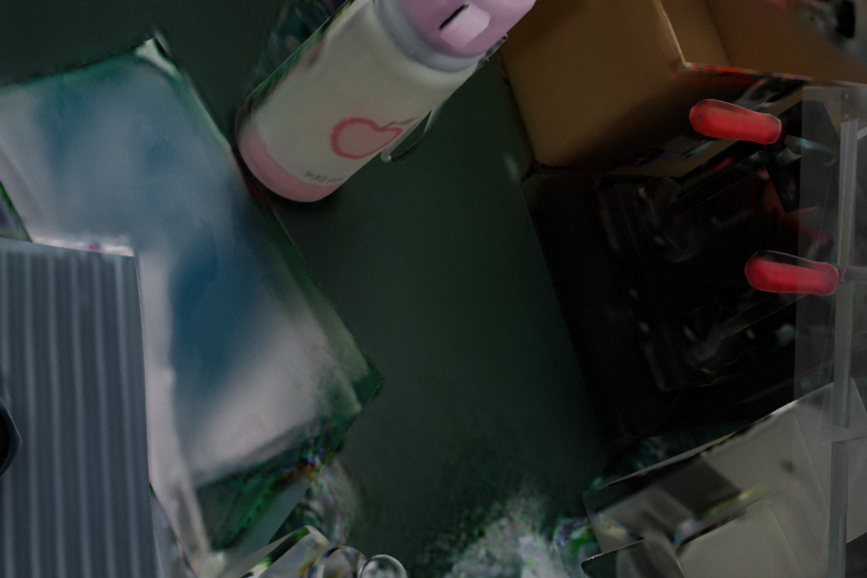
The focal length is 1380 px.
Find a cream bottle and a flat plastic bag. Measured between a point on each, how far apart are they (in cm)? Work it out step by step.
Cream bottle: at (387, 61), depth ≈ 71.2 cm
Flat plastic bag: at (121, 123), depth ≈ 76.0 cm
Gap in the image plane ≈ 15.2 cm
Depth gap = 76.0 − 71.2 = 4.8 cm
Straight-line distance = √(gap in the image plane² + depth gap²) = √(15.2² + 4.8²) = 15.9 cm
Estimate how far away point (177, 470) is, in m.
0.689
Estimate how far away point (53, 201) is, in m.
0.713
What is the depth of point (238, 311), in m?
0.754
